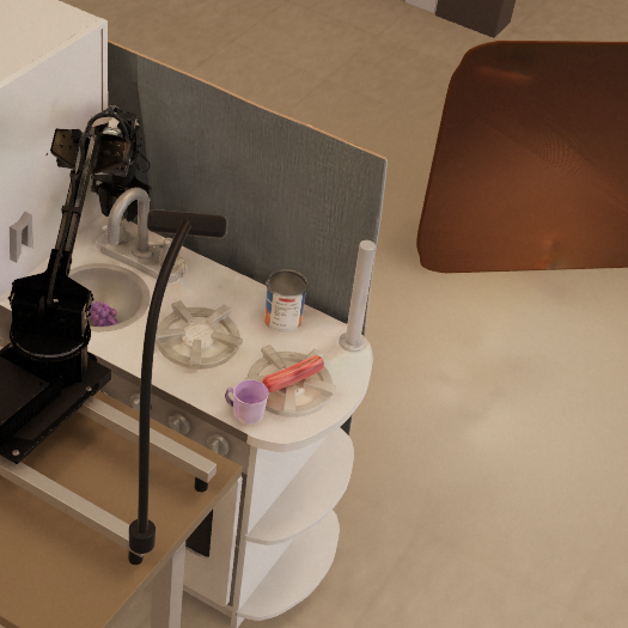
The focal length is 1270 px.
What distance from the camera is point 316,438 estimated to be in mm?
1888

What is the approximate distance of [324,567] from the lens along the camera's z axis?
7.365ft

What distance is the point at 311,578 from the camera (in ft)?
7.300

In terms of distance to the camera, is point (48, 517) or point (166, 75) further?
point (166, 75)

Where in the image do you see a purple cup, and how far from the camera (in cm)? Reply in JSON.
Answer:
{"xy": [256, 397], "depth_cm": 189.7}

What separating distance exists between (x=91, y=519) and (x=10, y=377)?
221 mm

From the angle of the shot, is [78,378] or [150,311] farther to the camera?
[78,378]

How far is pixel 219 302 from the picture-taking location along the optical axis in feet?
6.784

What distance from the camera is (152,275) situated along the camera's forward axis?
82.35 inches

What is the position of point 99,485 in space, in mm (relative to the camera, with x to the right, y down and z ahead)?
(-276, 221, 1642)

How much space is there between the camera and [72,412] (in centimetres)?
164.6

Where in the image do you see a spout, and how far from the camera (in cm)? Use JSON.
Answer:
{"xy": [113, 232], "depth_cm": 199.1}

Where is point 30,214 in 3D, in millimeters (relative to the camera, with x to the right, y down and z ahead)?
(-440, -154, 1975)

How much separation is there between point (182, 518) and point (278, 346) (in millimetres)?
456

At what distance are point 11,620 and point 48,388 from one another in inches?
11.75

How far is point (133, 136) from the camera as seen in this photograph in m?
2.036

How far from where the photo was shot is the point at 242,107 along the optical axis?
1967 millimetres

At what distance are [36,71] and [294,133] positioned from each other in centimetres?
39.3

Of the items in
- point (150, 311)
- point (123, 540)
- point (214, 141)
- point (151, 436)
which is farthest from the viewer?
point (214, 141)
